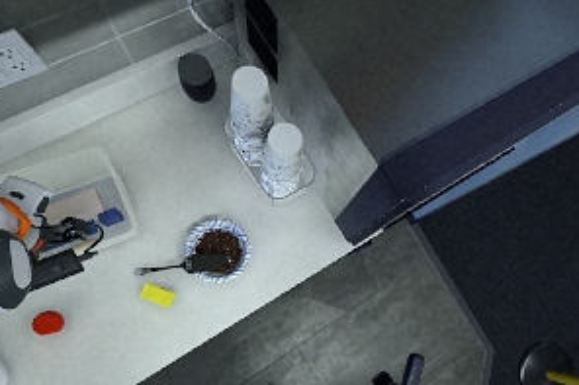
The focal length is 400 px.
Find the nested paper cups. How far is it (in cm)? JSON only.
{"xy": [245, 92], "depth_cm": 70.5}
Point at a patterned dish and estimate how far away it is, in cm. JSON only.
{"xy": [208, 225], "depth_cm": 95.6}
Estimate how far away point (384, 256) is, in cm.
202.1
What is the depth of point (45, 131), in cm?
90.4
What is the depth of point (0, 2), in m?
0.619
